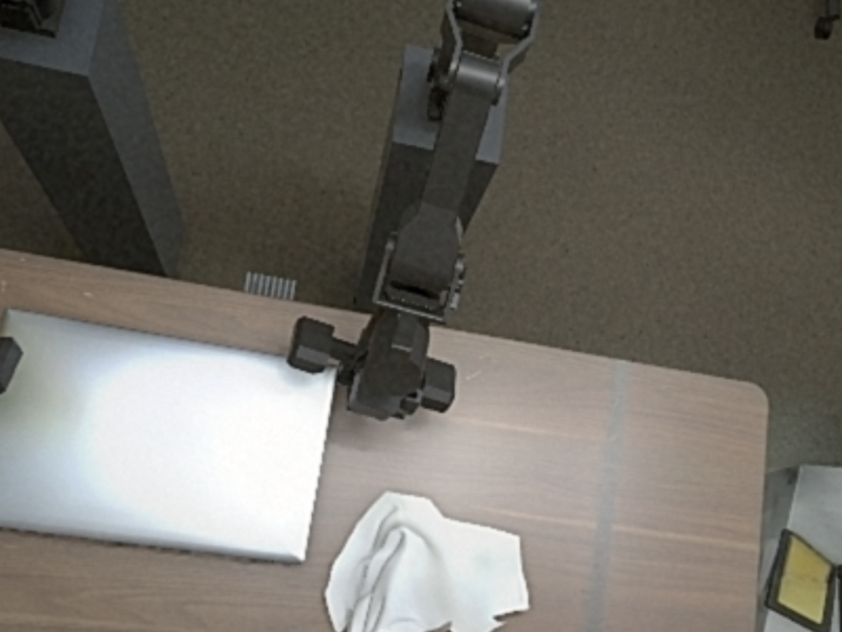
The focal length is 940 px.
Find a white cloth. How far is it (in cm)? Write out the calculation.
Location: (407, 588)
Endpoints: (328, 585), (519, 551)
Size in the image = sqrt((519 - 328)^2 + (585 - 551)^2) = 194 px
True size: about 22.7 cm
Depth = focal length * true size / size in the image = 940 * 22.7 / 194 = 110.0 cm
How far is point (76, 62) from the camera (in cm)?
111.2
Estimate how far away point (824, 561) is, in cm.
186.5
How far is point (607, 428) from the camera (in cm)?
121.0
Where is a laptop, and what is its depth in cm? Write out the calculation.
Location: (97, 411)
Endpoints: (126, 543), (163, 335)
Size in the image = sqrt((163 - 126)^2 + (543 - 335)^2) = 211 px
True size: about 23.4 cm
Depth = focal length * true size / size in the image = 940 * 23.4 / 211 = 104.2 cm
